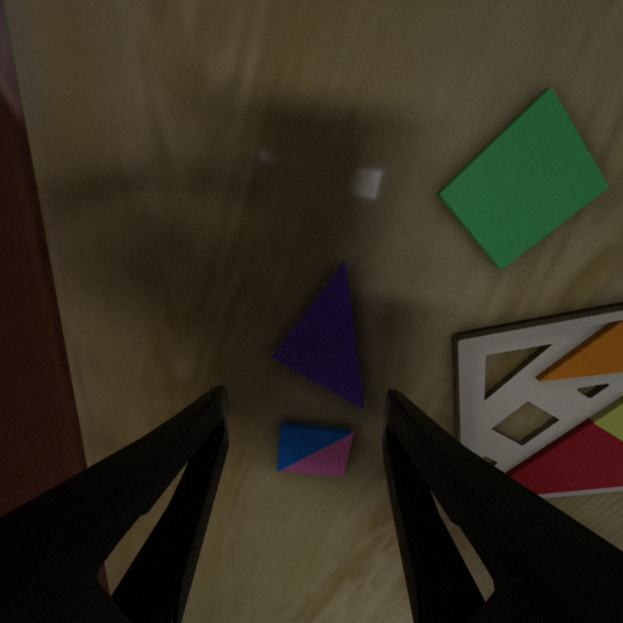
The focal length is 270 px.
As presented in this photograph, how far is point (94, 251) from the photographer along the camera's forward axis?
11.2 cm

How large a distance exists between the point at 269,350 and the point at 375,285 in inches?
2.32

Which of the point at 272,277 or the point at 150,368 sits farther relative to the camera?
the point at 150,368

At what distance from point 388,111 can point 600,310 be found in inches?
4.64

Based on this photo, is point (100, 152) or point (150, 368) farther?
point (150, 368)

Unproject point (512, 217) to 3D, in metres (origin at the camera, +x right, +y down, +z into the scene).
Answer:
(0.073, -0.034, 0.098)

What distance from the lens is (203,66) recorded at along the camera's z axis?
8.5 centimetres

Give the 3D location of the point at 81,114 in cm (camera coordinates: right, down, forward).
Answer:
(-7.8, -6.7, 9.1)

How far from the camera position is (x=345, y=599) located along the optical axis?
248 mm

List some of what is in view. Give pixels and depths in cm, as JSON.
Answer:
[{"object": "white tangram board", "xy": [475, 421], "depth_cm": 14.2}]

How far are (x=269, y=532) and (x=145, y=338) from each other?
0.581 ft

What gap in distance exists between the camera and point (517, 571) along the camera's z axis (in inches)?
1.52

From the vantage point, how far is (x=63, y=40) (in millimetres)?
83

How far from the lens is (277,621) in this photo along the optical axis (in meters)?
0.28

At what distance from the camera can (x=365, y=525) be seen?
0.19 metres

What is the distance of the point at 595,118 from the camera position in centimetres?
8.7

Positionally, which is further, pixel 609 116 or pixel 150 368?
pixel 150 368

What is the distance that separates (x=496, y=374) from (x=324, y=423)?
9.2 cm
